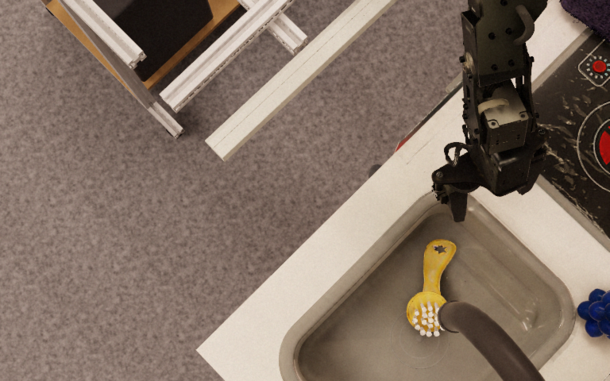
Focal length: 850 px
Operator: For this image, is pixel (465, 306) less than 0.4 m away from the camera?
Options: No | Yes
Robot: No
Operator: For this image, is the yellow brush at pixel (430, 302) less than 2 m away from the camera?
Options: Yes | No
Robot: Yes
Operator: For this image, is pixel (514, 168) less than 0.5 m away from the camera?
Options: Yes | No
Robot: No
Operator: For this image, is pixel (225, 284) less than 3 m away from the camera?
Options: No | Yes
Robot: Yes
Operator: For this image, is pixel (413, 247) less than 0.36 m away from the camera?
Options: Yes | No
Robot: No
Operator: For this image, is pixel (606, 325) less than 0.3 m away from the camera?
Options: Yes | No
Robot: No
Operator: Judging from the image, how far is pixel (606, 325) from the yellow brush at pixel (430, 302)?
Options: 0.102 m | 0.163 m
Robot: 0.163 m
